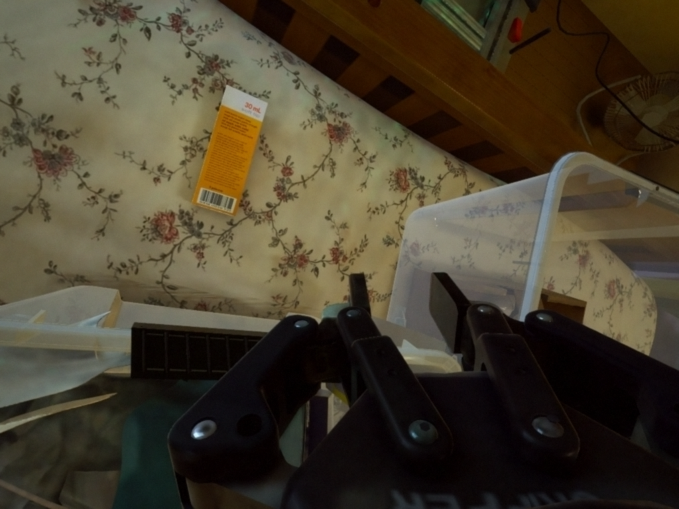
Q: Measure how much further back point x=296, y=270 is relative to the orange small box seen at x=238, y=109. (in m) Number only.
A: 0.092
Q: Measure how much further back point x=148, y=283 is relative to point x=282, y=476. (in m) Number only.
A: 0.341
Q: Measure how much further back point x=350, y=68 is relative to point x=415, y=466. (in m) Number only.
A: 0.427
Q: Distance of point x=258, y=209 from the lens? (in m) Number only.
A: 0.456
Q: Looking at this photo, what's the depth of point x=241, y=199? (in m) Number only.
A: 0.446
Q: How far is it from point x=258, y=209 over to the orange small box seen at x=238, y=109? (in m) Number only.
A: 0.122
